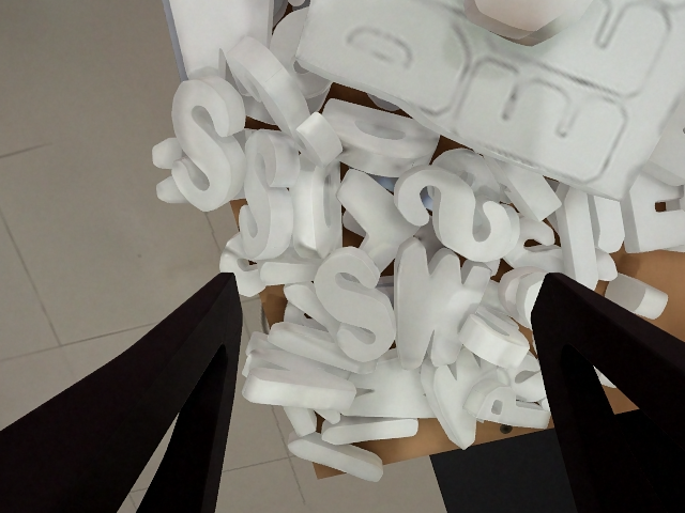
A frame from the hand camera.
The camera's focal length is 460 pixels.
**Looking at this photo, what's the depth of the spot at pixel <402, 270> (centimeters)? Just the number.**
23.4

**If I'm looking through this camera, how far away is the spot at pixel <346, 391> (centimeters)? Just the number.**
24.8

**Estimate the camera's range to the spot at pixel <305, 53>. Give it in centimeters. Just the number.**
17.3

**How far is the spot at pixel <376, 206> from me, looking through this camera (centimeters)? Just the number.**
23.9

